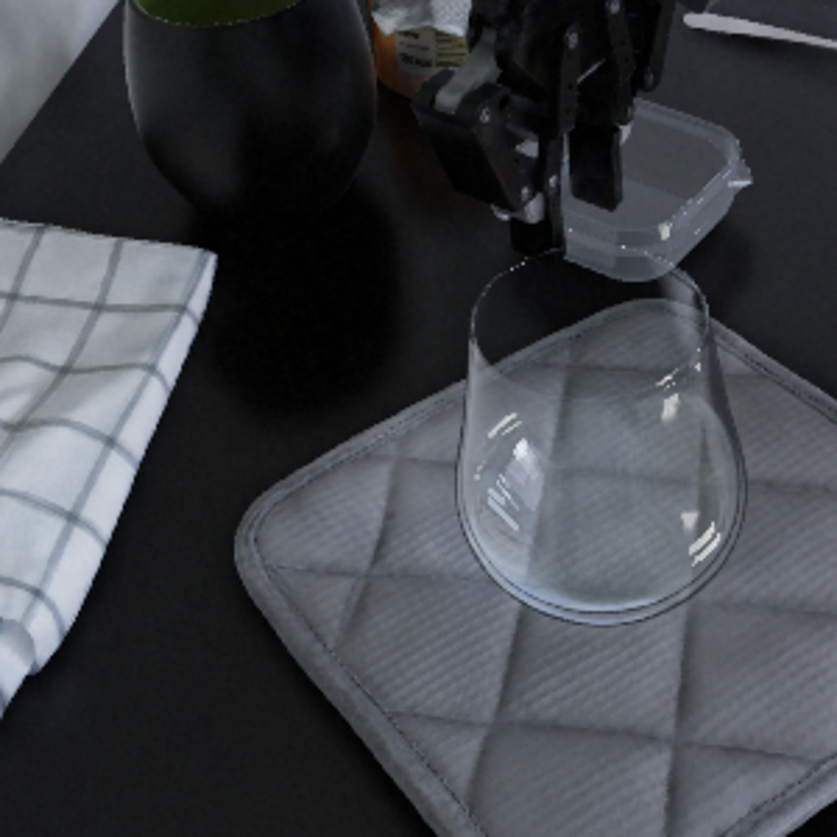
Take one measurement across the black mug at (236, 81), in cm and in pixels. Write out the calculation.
True span ≈ 10.3 cm
Edge pixels: (131, 108), (370, 48)
Span in pixels = sqrt((370 - 131)^2 + (108 - 48)^2) = 246 px
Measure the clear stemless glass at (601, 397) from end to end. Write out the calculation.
True span ≈ 11.4 cm
Edge pixels: (601, 246), (601, 627)
Span in pixels = 627 - 246 = 381 px
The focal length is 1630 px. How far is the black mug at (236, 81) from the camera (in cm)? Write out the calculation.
Distance from the camera = focal length * true span / span in pixels = 1630 * 10.3 / 246 = 68.2 cm
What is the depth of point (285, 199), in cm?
68.9
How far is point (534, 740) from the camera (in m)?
0.486
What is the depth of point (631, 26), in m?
0.640
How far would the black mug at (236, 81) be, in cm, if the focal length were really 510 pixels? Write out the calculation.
Distance from the camera = focal length * true span / span in pixels = 510 * 10.3 / 246 = 21.4 cm
